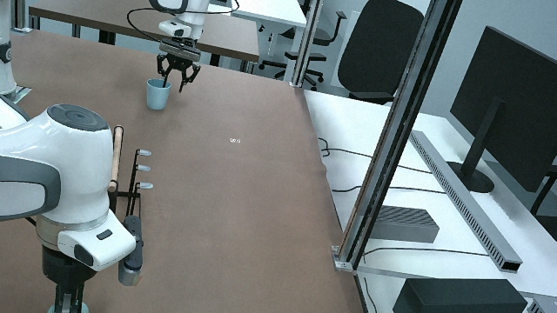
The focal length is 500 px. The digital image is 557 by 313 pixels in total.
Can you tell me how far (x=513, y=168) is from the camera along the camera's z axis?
150.9 cm

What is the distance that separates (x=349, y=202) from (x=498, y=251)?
16.05 inches

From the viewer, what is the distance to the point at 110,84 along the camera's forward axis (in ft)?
5.61

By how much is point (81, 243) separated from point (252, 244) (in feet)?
1.78

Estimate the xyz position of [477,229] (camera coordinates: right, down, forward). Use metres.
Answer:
(0.563, 0.206, 1.403)

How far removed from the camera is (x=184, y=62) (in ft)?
5.12

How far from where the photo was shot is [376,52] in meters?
2.77

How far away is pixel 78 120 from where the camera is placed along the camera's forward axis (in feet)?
1.91

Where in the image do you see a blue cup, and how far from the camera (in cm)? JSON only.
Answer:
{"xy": [157, 102], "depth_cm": 159.2}

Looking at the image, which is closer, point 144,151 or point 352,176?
point 144,151

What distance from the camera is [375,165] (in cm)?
100.4

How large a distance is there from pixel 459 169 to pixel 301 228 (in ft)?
2.69

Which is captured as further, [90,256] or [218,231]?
[218,231]

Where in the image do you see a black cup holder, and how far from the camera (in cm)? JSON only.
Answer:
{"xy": [117, 139], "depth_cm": 102.0}

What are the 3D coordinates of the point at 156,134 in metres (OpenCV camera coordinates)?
(-0.362, -0.066, 1.468)

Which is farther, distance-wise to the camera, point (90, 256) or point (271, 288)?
point (271, 288)

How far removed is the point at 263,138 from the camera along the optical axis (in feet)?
5.30

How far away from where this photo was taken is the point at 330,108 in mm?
2067

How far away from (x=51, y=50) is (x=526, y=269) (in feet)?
5.74
